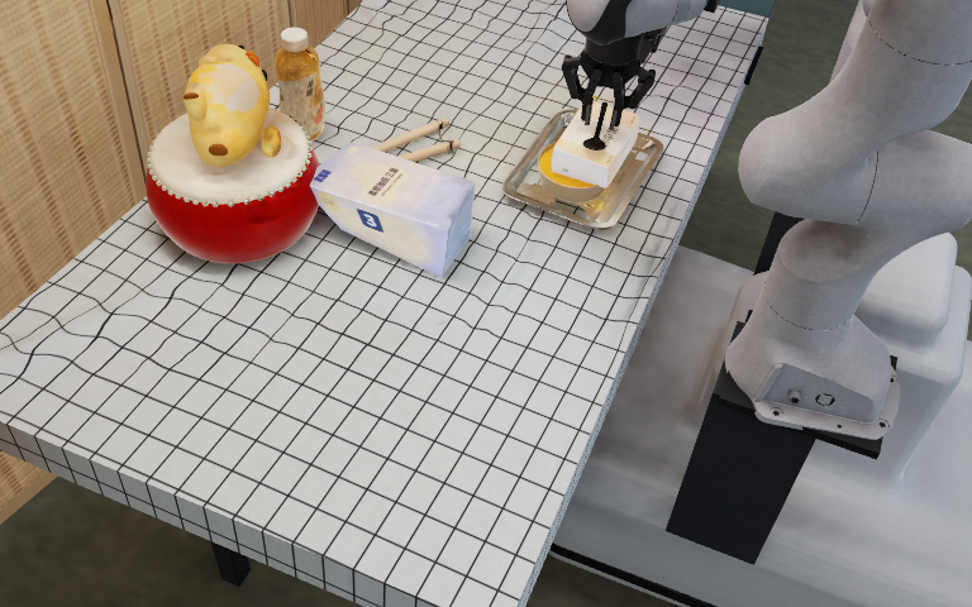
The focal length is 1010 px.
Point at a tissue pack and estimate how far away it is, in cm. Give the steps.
Pixel: (414, 232)
Opposite edges: (320, 164), (470, 235)
Apparent size = sqrt((470 - 320)^2 + (235 - 164)^2) = 166 px
Physical size: about 23.6 cm
Distance from the camera = focal length * physical size / apparent size = 1010 * 23.6 / 166 = 143.6 cm
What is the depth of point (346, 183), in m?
1.418
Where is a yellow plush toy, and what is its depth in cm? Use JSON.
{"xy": [219, 110], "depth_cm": 132.0}
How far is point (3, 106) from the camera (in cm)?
148.7
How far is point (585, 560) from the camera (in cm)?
176.9
